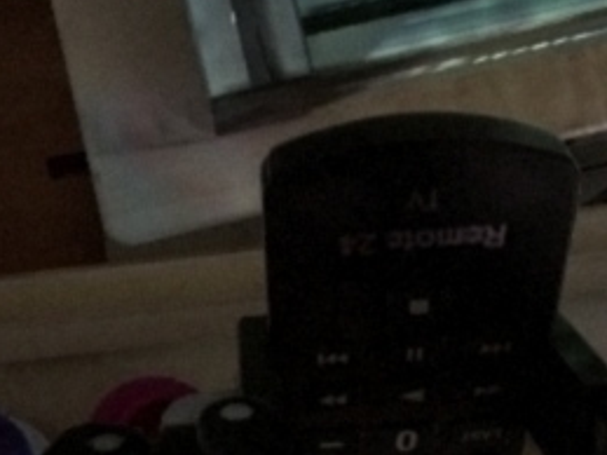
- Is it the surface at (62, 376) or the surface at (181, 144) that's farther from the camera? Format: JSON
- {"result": "surface at (62, 376)"}
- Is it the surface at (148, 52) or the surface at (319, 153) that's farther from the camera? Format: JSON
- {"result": "surface at (148, 52)"}
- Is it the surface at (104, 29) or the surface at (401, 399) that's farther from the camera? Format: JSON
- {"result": "surface at (104, 29)"}
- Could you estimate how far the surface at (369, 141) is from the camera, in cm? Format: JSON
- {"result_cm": 13.5}
